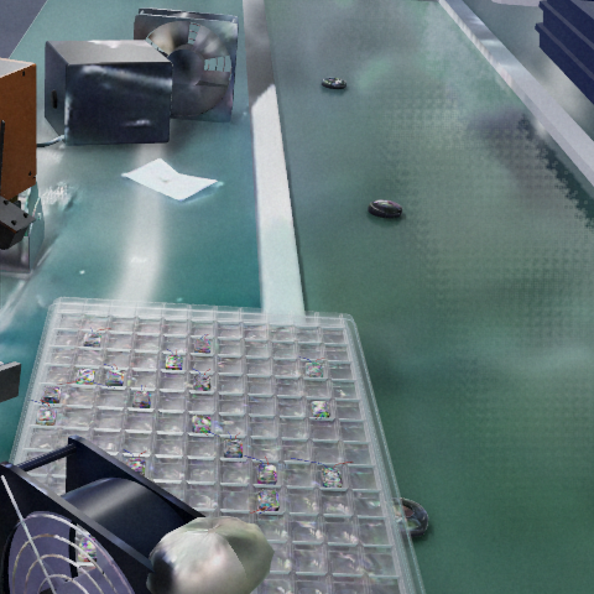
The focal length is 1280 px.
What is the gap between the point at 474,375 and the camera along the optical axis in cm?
125.7

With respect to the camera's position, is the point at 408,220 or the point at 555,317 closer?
the point at 555,317

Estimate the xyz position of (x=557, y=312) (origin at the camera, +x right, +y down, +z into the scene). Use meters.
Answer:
(0.287, 0.017, 1.420)

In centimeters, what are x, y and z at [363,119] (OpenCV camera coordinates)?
(10.7, -28.6, 207.5)

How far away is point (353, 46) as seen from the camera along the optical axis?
2.563 metres

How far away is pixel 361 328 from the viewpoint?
1.334 metres

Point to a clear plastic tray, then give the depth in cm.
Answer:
(361, 557), 88.7 cm

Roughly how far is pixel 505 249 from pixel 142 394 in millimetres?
660

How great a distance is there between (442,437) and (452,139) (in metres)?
0.960

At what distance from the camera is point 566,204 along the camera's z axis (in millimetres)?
1768

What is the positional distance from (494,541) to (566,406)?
25.7 cm

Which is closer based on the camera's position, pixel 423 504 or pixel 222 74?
pixel 423 504

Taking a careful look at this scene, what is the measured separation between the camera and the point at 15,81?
2.806 ft

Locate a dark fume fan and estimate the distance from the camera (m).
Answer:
(160,568), 0.633 m

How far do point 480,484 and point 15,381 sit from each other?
16.49 inches

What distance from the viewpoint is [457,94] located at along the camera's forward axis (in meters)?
2.279

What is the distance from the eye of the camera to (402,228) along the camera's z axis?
5.325 feet

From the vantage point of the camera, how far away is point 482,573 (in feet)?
3.127

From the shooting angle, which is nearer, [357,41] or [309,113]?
[309,113]
